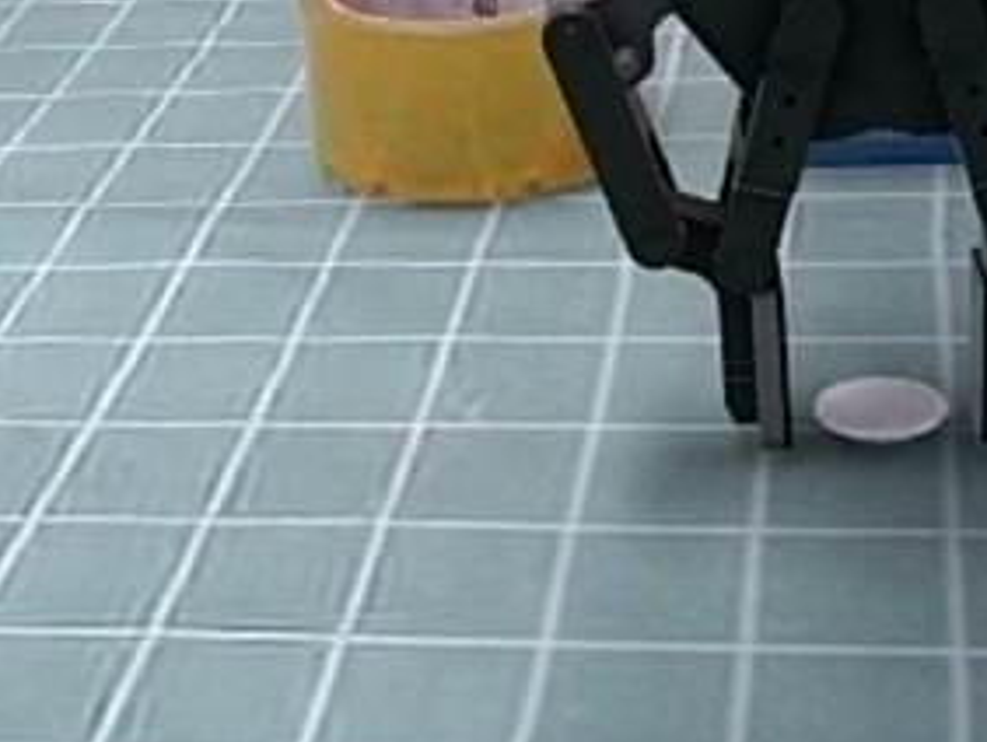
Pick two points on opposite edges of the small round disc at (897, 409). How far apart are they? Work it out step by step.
Physical size ≈ 2.8 cm
Edge pixels: (812, 409), (947, 409)
Size in the image = 947 - 812 = 135 px
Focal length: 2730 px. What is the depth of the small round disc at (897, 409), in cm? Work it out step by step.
Distance from the camera = focal length · physical size / size in the image = 2730 · 2.8 / 135 = 56.6 cm
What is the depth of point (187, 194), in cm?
77.0
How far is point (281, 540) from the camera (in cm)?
57.2
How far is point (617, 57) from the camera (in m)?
0.555
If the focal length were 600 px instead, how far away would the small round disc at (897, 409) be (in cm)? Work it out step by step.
Distance from the camera = focal length · physical size / size in the image = 600 · 2.8 / 135 = 12.4 cm
